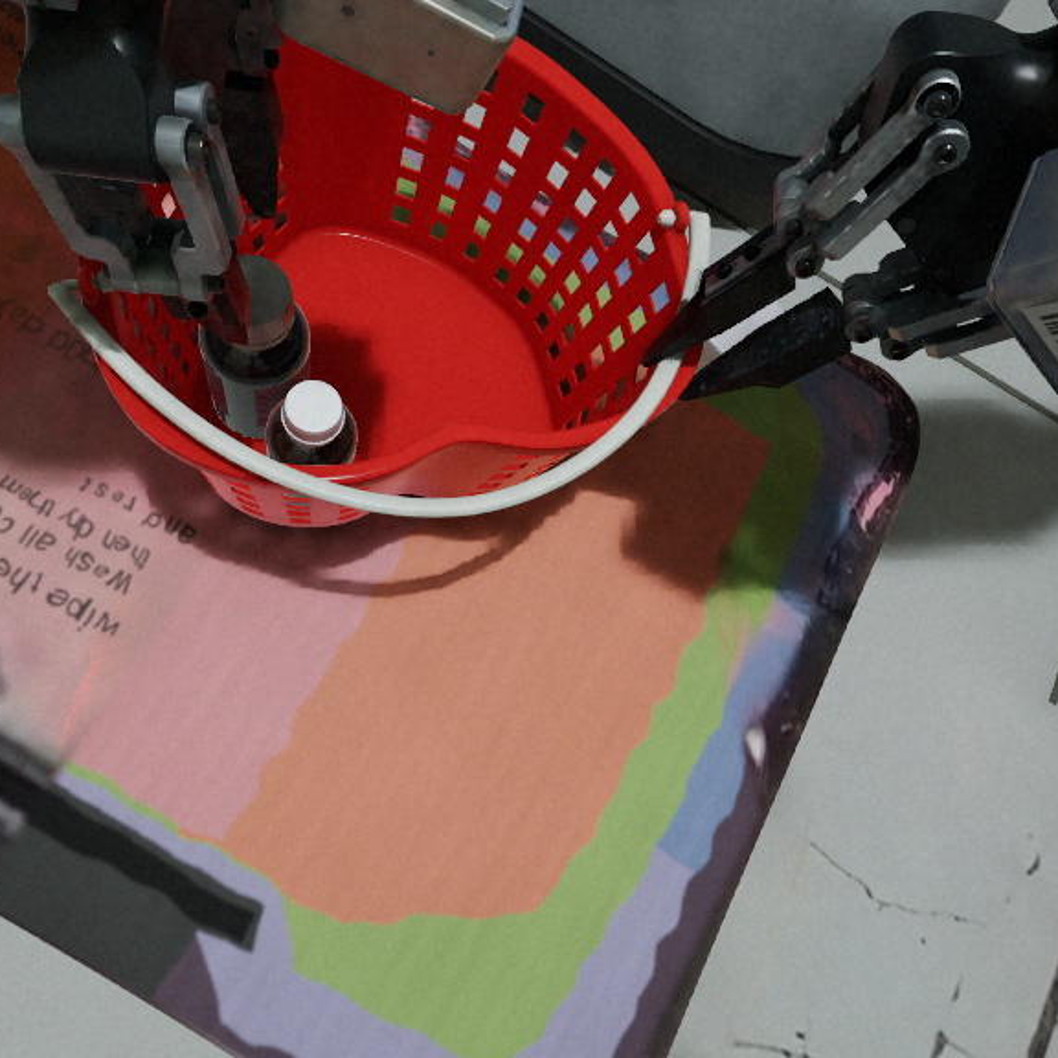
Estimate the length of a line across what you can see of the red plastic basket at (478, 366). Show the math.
Actual span ≈ 20.0 cm
Edges: (220, 494), (594, 96)
Span in the image = √((594 - 220)² + (494 - 96)²) = 546 px
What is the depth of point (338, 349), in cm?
39.9
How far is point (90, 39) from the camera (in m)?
0.15
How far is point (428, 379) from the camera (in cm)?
40.5
